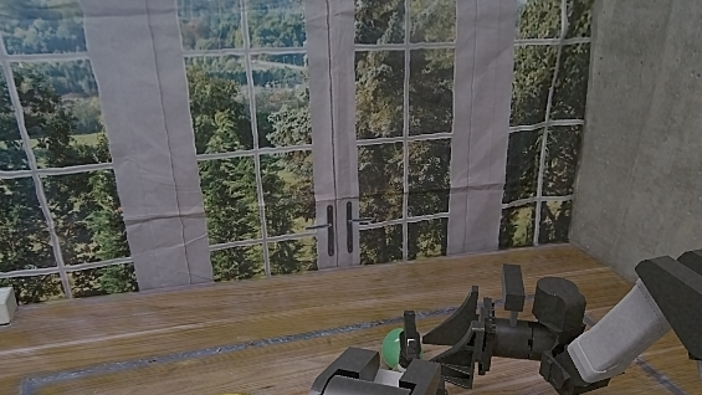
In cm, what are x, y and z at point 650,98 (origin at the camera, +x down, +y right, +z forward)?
(-22.4, 68.1, 131.8)

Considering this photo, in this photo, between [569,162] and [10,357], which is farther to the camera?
[569,162]

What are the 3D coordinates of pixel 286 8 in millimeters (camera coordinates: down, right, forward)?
(-359, -118, 1201)

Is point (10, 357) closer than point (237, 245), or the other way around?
point (10, 357)

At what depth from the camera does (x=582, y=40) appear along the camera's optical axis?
145.5cm

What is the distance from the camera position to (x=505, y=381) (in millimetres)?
1002

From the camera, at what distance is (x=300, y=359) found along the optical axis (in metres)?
1.068

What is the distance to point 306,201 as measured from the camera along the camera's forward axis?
1343 millimetres

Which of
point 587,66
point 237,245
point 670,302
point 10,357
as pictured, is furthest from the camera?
point 587,66

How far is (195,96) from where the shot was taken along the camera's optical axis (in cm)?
120.0

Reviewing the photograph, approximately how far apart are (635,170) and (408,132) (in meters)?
0.548

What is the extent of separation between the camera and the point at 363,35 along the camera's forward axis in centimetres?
126.9

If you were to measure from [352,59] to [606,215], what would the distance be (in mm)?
749

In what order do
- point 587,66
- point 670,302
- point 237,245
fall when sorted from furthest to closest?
1. point 587,66
2. point 237,245
3. point 670,302

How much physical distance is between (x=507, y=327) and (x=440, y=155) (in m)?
0.659

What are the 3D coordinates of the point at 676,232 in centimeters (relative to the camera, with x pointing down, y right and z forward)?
(7.6, 71.8, 124.7)

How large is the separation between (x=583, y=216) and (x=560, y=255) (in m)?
0.133

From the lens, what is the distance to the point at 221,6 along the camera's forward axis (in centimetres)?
116.3

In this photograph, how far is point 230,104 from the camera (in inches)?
48.31

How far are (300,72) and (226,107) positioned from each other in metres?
0.161

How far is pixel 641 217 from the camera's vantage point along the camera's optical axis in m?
1.348

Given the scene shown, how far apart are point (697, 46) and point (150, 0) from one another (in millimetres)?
1058
